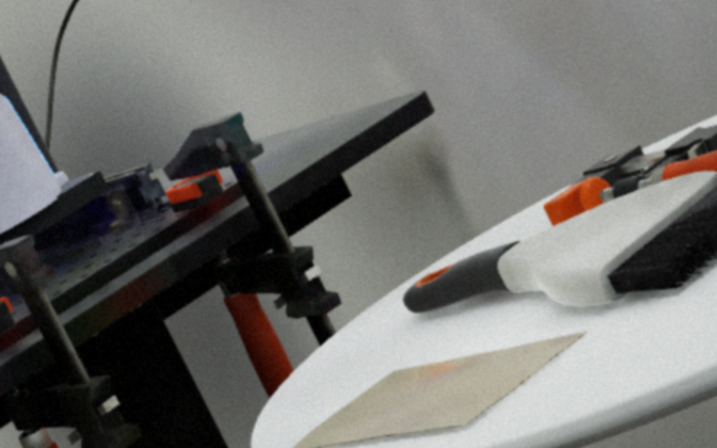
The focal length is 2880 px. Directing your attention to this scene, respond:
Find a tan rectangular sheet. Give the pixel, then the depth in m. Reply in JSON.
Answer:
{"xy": [387, 402], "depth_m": 1.688}

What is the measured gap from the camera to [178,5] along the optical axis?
3689 millimetres

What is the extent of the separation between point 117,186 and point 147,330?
13.9 centimetres

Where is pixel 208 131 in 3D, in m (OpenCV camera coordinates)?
(-0.106, -0.066, 2.047)

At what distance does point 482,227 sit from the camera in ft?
11.546

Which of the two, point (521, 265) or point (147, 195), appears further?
point (147, 195)

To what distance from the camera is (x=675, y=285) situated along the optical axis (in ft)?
5.346

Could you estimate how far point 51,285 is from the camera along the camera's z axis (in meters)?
2.069

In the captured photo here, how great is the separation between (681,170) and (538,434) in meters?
0.380

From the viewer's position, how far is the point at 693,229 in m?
1.661

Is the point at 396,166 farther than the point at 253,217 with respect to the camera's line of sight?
Yes

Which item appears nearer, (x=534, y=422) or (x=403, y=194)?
(x=534, y=422)

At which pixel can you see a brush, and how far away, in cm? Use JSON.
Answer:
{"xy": [653, 240], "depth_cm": 168.7}

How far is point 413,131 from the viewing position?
3.523 m

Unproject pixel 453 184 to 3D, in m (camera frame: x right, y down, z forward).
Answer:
(0.115, -0.049, 3.519)

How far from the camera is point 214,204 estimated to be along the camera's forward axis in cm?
210.8

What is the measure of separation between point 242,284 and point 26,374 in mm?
232

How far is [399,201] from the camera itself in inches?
141.32

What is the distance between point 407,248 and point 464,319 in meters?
1.805
